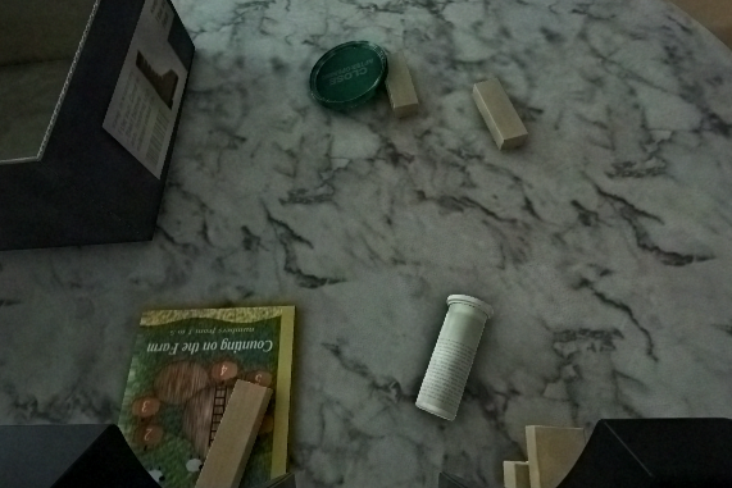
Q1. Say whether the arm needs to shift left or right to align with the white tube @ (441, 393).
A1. Hmm, right.

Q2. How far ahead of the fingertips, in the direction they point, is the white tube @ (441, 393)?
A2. The white tube @ (441, 393) is 0.10 m ahead.

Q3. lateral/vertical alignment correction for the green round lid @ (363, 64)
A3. I'd say 0.00 m to the left and 0.19 m up.

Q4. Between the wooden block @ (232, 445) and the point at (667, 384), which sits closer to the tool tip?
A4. The wooden block @ (232, 445).

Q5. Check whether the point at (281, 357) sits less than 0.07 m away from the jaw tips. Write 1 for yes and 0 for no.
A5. 0

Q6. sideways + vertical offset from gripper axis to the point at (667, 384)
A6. The in-plane displacement from the gripper axis to the point at (667, 384) amounts to 0.22 m to the right and 0.04 m down.

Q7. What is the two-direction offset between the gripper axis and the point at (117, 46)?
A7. 0.21 m to the left and 0.19 m up.

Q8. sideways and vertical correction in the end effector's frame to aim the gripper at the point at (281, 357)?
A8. The in-plane displacement from the gripper axis to the point at (281, 357) amounts to 0.07 m to the left and 0.04 m down.

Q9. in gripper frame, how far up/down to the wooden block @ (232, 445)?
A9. The TCP, moving up or down in the gripper's frame to center on the wooden block @ (232, 445), needs to go 0.07 m down.

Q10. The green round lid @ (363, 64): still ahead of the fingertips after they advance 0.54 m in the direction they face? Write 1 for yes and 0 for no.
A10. 0

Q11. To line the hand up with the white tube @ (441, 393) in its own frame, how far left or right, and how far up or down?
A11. The alignment correction needed for the white tube @ (441, 393) in the gripper's own frame is 0.05 m to the right and 0.04 m down.

